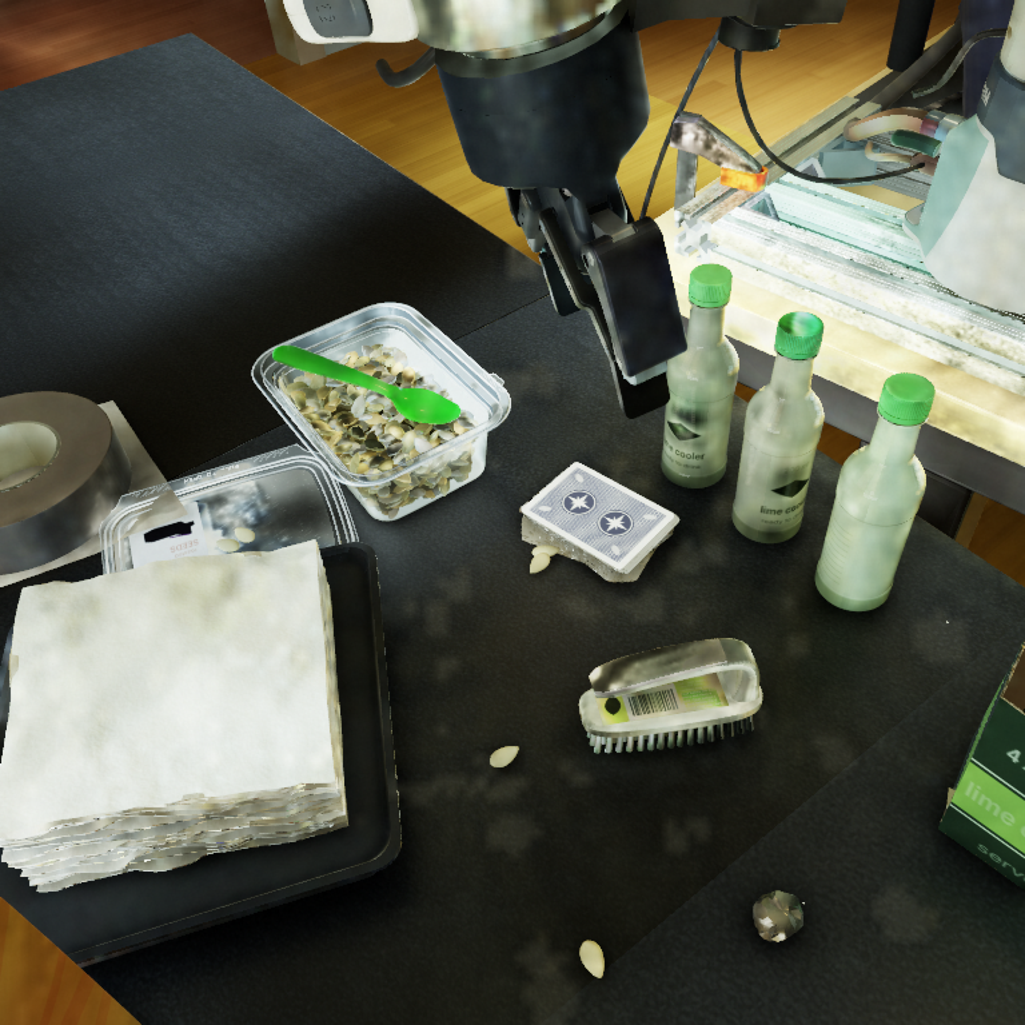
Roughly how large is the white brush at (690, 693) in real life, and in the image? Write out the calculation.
Actual size ~ 10.1 cm
Endpoints: (579, 712), (759, 682)
Size in the image = sqrt((759 - 579)**2 + (712 - 682)**2) = 182 px
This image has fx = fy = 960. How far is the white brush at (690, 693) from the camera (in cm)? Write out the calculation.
Distance = focal length * actual size / size in the image = 960 * 10.1 / 182 = 53.3 cm
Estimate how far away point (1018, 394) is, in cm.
67.6
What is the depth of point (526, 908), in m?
0.498
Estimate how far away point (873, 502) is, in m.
0.542
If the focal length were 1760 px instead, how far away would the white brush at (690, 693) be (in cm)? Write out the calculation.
Distance = focal length * actual size / size in the image = 1760 * 10.1 / 182 = 97.7 cm
